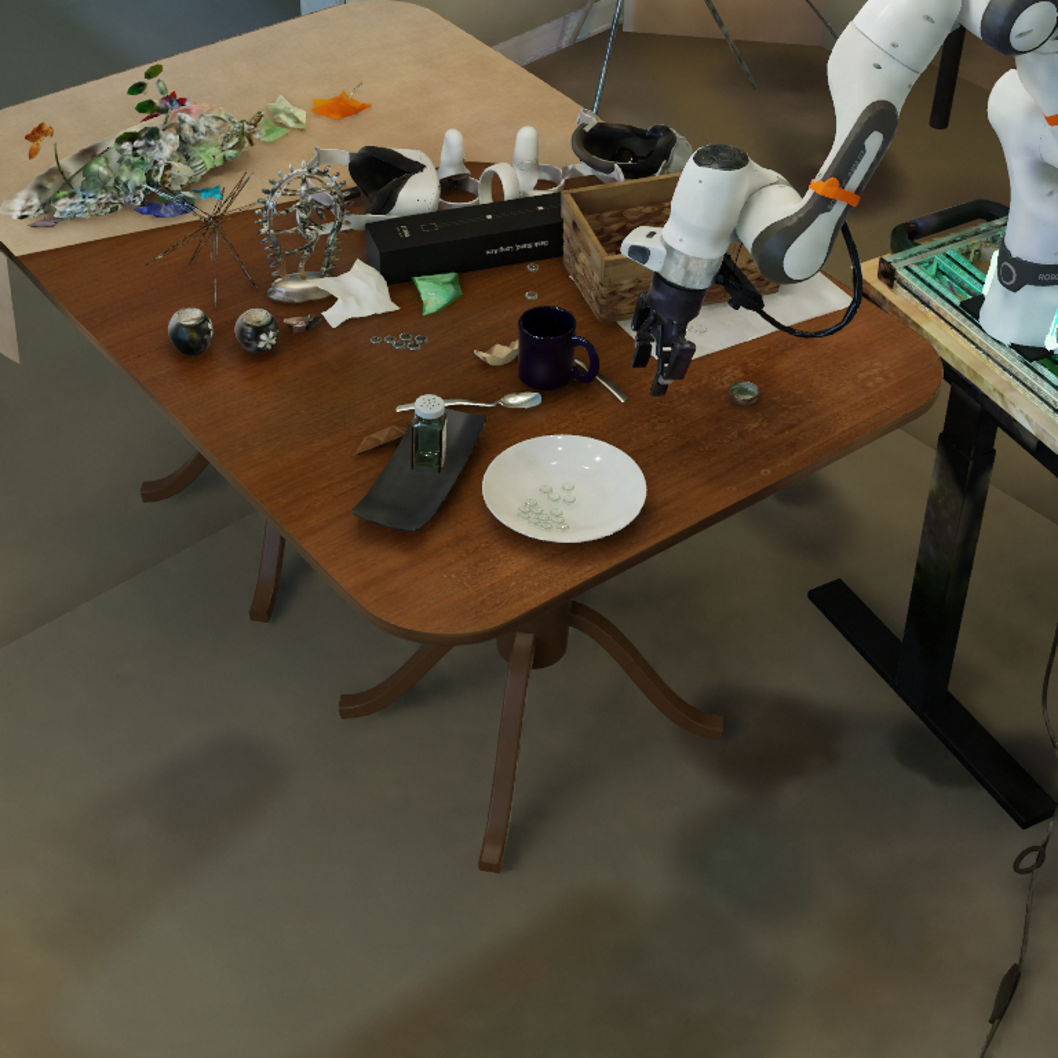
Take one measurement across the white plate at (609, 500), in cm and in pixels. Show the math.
True size: about 21.8 cm
Opposite edges: (482, 489), (646, 489)
Size in pixels = 646 - 482 = 164 px
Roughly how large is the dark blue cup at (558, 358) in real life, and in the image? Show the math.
True size: about 11.8 cm
Opposite edges: (558, 307), (558, 389)
Size in pixels = 389 - 307 = 82 px
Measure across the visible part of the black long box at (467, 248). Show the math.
True size: about 10.2 cm
Opposite edges: (460, 208), (471, 271)
Size in pixels = sqrt((471 - 460)^2 + (271 - 208)^2) = 64 px
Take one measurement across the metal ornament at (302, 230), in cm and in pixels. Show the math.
True size: about 13.1 cm
Opposite edges: (257, 230), (344, 230)
Size in pixels = 344 - 257 = 87 px
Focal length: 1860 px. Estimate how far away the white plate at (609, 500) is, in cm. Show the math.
Distance = focal length * true size / size in pixels = 1860 * 21.8 / 164 = 247.2 cm
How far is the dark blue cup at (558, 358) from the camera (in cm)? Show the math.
Distance = focal length * true size / size in pixels = 1860 * 11.8 / 82 = 267.7 cm
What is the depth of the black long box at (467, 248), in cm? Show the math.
Distance = focal length * true size / size in pixels = 1860 * 10.2 / 64 = 296.4 cm
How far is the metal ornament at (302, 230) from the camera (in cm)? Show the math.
Distance = focal length * true size / size in pixels = 1860 * 13.1 / 87 = 280.1 cm
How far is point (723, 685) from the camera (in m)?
3.349
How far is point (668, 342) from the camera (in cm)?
251.2
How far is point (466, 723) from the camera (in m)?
3.276
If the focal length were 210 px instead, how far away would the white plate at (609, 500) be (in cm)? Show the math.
Distance = focal length * true size / size in pixels = 210 * 21.8 / 164 = 27.9 cm
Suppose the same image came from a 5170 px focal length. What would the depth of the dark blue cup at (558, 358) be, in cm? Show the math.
Distance = focal length * true size / size in pixels = 5170 * 11.8 / 82 = 744.0 cm
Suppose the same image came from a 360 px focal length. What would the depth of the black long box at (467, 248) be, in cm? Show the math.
Distance = focal length * true size / size in pixels = 360 * 10.2 / 64 = 57.4 cm
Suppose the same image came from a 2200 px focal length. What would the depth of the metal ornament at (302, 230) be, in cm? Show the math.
Distance = focal length * true size / size in pixels = 2200 * 13.1 / 87 = 331.3 cm
